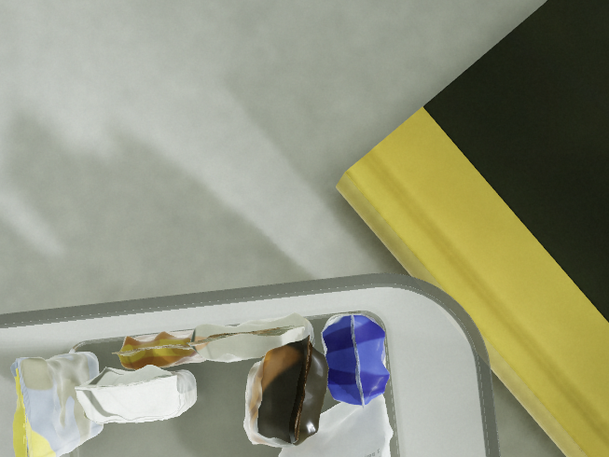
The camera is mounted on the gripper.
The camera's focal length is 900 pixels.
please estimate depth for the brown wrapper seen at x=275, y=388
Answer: 267 mm.
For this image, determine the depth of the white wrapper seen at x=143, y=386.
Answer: 277 mm.
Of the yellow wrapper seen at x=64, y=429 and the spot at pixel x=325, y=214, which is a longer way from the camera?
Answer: The spot at pixel x=325, y=214.
